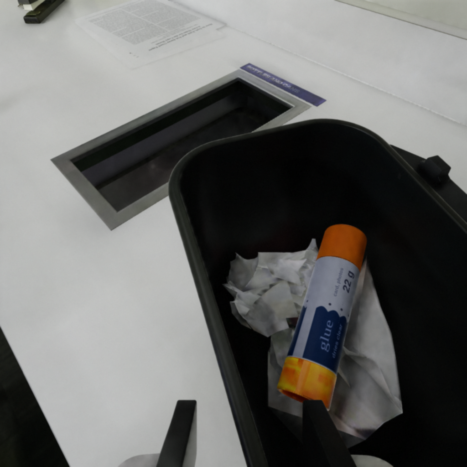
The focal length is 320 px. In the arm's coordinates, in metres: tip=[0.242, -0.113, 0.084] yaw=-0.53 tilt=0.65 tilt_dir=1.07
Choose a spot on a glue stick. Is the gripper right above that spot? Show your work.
Glue stick: pixel (322, 305)
Going straight down, the gripper lands at: (246, 448)
Error right in the image ~ 0.041 m
Error up in the image ~ 0.058 m
Image right, in the arm's axes = (cos(yaw), sin(yaw)) = (cos(-0.53), sin(-0.53)) = (0.863, -0.506)
Image up, in the arm's axes = (-sin(yaw), cos(yaw)) = (0.506, 0.863)
Move = error right * image right + error up * image up = 0.041 * (0.863, -0.506) + 0.058 * (0.506, 0.863) = (0.065, 0.029) m
Goal = tip + move = (0.242, -0.113) + (0.065, 0.029) = (0.307, -0.084) m
Length of the move = sqrt(0.065**2 + 0.029**2) = 0.071 m
Lined up (within 0.02 m)? 0.071 >= 0.02, so no
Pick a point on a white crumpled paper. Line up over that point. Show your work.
White crumpled paper: pixel (287, 275)
Going straight down, the gripper lands at: (246, 448)
Error right in the image ~ 0.030 m
Error up in the image ~ 0.095 m
Image right, in the arm's axes = (cos(yaw), sin(yaw)) = (cos(-0.53), sin(-0.53)) = (0.863, -0.506)
Image up, in the arm's axes = (-sin(yaw), cos(yaw)) = (0.506, 0.863)
Move = error right * image right + error up * image up = 0.030 * (0.863, -0.506) + 0.095 * (0.506, 0.863) = (0.074, 0.067) m
Goal = tip + move = (0.242, -0.113) + (0.074, 0.067) = (0.316, -0.046) m
Length of the move = sqrt(0.074**2 + 0.067**2) = 0.100 m
Lined up before moving (within 0.02 m)? 0.100 >= 0.02, so no
